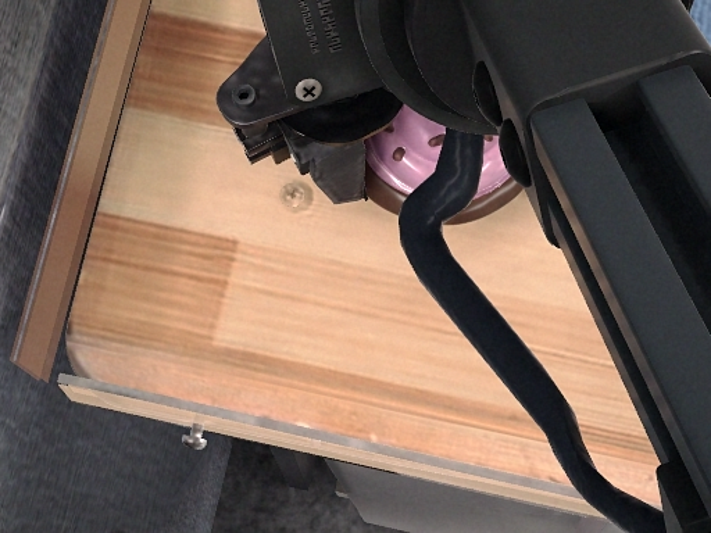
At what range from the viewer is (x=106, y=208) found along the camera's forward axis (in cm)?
50.3

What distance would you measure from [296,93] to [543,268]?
0.246 meters

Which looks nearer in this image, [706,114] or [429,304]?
[706,114]

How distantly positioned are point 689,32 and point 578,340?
0.925ft

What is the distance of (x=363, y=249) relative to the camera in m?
0.496

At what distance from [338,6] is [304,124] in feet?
0.528

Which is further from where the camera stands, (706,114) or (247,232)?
(247,232)

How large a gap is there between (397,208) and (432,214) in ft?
0.602

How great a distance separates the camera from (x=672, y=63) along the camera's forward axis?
208 millimetres

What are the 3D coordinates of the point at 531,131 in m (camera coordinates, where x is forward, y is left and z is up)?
(0.210, -0.021, 0.016)

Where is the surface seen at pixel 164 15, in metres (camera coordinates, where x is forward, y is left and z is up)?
(0.515, 0.055, 0.073)

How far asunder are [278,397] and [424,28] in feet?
0.857

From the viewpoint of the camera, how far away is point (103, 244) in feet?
1.643

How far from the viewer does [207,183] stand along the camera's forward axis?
0.503m

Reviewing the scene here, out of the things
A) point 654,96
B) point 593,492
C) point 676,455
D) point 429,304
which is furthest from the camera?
point 429,304

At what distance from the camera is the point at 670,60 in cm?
20.7

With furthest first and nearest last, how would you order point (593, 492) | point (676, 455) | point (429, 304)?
point (429, 304)
point (593, 492)
point (676, 455)

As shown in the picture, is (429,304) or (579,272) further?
(429,304)

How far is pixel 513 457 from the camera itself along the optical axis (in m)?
0.481

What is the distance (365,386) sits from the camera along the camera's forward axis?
1.600 ft

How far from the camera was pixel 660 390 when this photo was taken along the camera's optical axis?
0.174m

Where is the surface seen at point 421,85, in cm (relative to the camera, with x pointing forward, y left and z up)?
(24.9, -0.9, 2.5)
